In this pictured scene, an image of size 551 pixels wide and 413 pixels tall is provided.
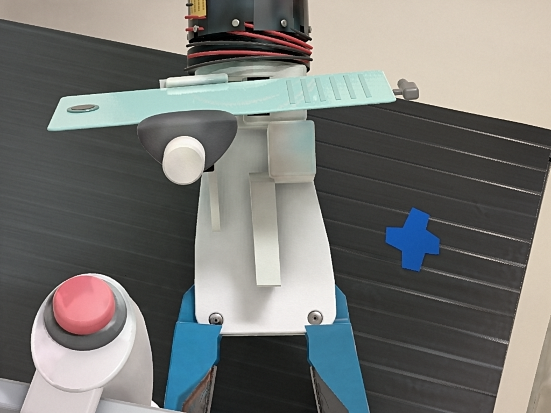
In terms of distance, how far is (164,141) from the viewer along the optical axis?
0.772m

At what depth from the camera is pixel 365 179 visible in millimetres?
1009

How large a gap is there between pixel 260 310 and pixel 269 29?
132 mm

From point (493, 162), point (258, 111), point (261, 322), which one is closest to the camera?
point (258, 111)

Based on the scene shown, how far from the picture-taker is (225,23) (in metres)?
0.855

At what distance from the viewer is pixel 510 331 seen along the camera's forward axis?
37.65 inches

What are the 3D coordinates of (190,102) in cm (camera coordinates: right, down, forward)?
(-3.7, -4.5, 81.0)

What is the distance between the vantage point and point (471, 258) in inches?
38.62

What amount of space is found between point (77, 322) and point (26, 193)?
0.391m

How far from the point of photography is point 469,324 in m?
0.959

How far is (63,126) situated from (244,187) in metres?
0.125

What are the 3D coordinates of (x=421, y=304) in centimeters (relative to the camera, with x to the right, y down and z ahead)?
(7.6, 5.1, 96.6)

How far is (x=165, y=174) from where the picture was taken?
29.78 inches

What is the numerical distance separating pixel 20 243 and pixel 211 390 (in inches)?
6.51

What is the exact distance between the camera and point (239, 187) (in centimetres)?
88.0

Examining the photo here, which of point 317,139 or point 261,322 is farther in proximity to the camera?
point 317,139

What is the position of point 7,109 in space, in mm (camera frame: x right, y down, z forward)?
(-149, -54, 1036)

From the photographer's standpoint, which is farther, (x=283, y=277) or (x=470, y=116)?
(x=470, y=116)

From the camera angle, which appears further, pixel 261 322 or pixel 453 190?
pixel 453 190

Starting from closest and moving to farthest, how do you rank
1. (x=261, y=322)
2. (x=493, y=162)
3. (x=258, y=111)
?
(x=258, y=111) → (x=261, y=322) → (x=493, y=162)

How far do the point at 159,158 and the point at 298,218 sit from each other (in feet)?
0.397

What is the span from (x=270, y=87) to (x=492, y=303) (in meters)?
0.206

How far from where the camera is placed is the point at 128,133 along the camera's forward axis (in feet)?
3.369
